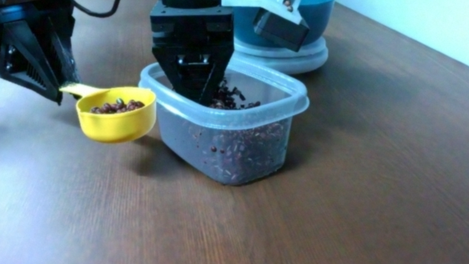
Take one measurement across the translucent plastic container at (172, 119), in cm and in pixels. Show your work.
True size ≈ 14.5 cm
Edges: (141, 79), (287, 143)
Size in pixels = √((287 − 141)² + (143 − 79)²) = 159 px
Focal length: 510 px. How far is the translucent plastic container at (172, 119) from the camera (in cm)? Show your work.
Distance = focal length × true size ÷ size in pixels = 510 × 14.5 ÷ 159 = 46.5 cm
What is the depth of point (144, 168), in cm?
46.3
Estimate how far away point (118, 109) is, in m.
0.429
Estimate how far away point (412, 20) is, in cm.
90.4
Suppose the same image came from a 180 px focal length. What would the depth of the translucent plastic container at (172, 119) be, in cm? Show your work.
Distance = focal length × true size ÷ size in pixels = 180 × 14.5 ÷ 159 = 16.4 cm
